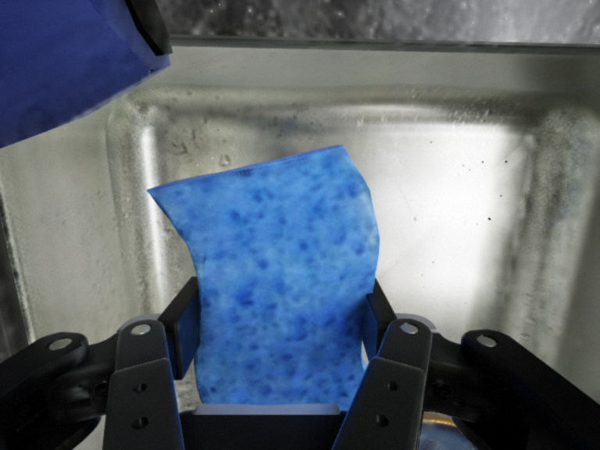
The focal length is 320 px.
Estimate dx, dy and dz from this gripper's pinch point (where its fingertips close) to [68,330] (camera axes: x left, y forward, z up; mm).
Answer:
(139, 59, -36)

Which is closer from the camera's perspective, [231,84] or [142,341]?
[142,341]

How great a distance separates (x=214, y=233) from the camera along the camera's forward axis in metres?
0.111

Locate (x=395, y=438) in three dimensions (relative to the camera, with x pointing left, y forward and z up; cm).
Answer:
(-1.6, 5.2, -3.5)

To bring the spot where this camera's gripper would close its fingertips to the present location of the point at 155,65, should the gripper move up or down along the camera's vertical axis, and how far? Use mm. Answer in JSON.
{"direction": "up", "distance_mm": 40}

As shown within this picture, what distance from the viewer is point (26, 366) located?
75 millimetres

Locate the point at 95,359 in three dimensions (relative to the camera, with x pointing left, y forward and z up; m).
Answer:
(0.055, 0.085, -0.036)

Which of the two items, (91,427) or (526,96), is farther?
(526,96)

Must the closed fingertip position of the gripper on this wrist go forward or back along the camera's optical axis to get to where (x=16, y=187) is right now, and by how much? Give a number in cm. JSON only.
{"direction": "forward", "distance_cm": 2.1}

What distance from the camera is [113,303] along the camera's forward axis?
247 millimetres

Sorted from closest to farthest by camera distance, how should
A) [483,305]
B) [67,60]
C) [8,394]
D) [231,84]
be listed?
[67,60] < [8,394] < [231,84] < [483,305]

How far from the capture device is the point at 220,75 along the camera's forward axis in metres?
0.199

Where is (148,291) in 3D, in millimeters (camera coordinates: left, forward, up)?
(139, 290, -61)

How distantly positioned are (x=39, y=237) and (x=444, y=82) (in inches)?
10.83

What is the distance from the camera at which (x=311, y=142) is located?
0.276 meters

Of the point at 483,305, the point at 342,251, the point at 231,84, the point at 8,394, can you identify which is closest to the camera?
the point at 8,394

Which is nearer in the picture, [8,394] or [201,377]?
[8,394]

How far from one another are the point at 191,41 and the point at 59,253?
15.0 cm

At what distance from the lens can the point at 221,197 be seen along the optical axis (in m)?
0.108

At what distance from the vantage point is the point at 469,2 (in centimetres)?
12.6

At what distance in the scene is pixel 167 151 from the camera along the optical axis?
0.899 ft

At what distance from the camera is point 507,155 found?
0.282 meters

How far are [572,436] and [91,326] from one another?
0.257 m

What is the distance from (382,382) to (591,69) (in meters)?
0.216

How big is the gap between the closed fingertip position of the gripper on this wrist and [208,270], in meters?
0.040

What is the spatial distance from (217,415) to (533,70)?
0.226 metres

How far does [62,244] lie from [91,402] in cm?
14.6
